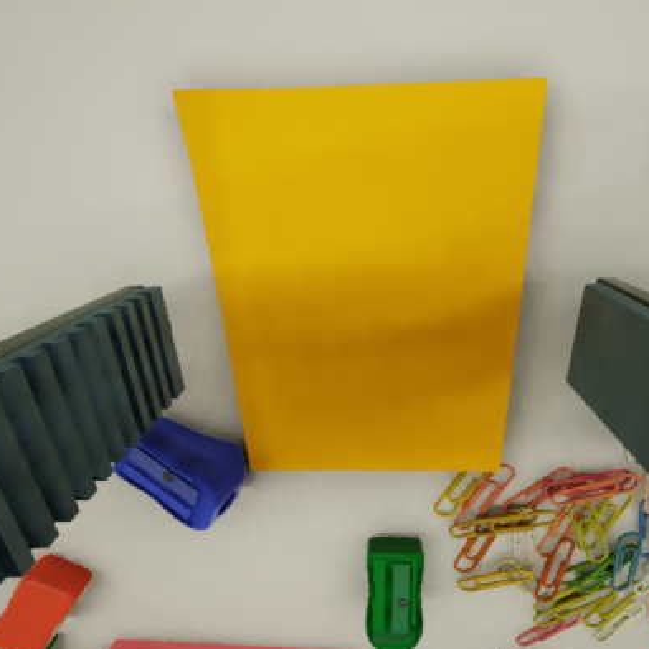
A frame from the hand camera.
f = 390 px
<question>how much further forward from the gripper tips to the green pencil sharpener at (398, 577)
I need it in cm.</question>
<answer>1.2 cm</answer>
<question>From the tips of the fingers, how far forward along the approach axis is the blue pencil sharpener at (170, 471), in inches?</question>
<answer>0.4 in</answer>
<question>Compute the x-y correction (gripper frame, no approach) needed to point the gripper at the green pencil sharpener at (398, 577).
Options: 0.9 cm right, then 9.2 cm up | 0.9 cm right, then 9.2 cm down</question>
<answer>0.9 cm right, then 9.2 cm down</answer>
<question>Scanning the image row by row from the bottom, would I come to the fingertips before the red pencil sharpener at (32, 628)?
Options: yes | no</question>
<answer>no</answer>
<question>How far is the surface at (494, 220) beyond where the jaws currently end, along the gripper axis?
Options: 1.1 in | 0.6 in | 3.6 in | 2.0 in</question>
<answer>0.6 in</answer>
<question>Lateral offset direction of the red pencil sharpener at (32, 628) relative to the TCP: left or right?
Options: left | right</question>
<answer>left</answer>
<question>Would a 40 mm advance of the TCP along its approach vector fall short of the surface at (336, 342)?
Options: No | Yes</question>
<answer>No</answer>
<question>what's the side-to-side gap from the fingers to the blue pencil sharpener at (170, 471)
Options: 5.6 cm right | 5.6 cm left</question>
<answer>5.6 cm left</answer>
